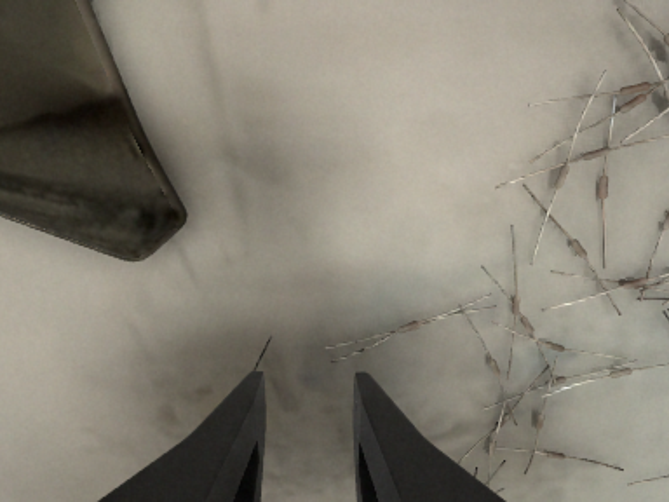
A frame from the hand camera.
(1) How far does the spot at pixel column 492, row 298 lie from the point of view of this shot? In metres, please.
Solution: The depth is 0.168m.
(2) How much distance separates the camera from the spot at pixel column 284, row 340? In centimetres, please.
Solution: 17.2cm.
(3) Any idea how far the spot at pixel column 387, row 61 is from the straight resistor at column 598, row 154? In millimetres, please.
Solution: Somewhere around 64mm.
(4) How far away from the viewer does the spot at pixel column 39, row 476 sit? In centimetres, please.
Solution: Depth: 19.3cm.
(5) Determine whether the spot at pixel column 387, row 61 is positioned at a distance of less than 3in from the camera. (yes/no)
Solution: no
